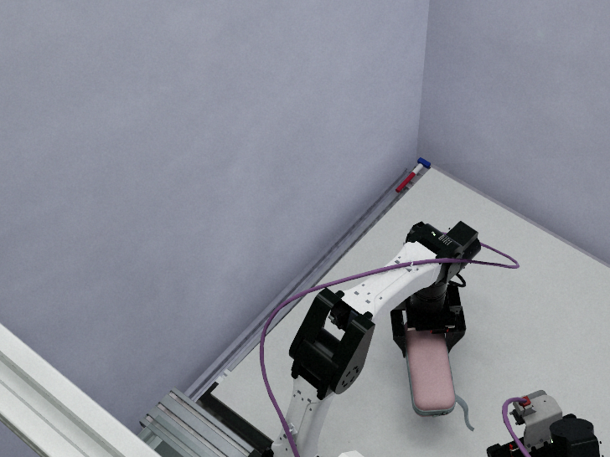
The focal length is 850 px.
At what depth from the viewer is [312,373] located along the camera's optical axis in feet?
3.924

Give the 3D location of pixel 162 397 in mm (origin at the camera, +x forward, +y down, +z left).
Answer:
(1580, 315, 265)

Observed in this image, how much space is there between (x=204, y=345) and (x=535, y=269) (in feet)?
2.233

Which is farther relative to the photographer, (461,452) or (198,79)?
(461,452)

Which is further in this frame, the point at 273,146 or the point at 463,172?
the point at 463,172

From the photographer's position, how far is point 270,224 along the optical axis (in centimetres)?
155.6

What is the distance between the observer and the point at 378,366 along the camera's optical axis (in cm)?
159.8

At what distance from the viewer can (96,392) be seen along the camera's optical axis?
4.552ft

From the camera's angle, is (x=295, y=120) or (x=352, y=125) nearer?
(x=295, y=120)

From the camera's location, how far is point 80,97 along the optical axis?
1.013 metres

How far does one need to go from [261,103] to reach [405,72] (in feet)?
1.478

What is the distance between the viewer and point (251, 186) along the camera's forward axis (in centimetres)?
143.1

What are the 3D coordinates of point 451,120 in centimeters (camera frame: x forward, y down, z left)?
(177.4, -22.8, -30.7)

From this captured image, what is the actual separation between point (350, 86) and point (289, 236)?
1.040ft

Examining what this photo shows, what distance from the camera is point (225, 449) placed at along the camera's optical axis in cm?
151.8

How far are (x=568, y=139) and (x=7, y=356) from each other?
1.282m

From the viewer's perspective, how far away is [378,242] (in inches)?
69.52

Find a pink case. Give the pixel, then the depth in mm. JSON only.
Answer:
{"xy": [426, 372], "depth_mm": 1419}
